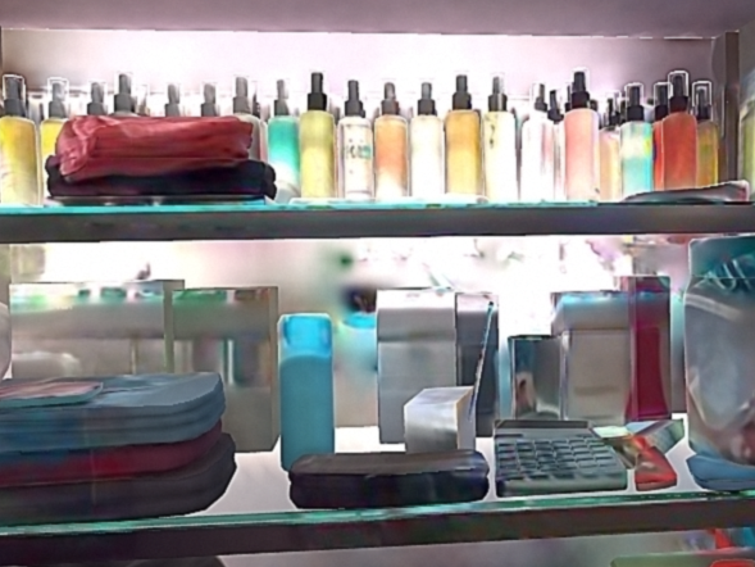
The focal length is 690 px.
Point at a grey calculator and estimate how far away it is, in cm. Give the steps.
Location: (532, 465)
Edge pixels: (493, 458), (618, 458)
Span in the image = 618 − 493 = 125 px
True span ≈ 11.7 cm
Distance = focal length × true span ÷ span in the image = 690 × 11.7 ÷ 125 = 64.6 cm
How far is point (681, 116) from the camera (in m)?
0.800
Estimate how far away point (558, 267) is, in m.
0.913
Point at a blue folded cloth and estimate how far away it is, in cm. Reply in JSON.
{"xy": [30, 426], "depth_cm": 56.4}
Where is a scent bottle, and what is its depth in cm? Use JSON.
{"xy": [497, 114], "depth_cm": 78.5}
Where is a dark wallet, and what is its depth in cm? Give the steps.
Location: (350, 475)
Edge pixels: (291, 482), (486, 476)
Span in the image = √((486 − 291)² + (482 − 476)²) = 195 px
True span ≈ 17.0 cm
Distance = focal length × true span ÷ span in the image = 690 × 17.0 ÷ 195 = 60.2 cm
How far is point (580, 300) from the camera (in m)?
0.814
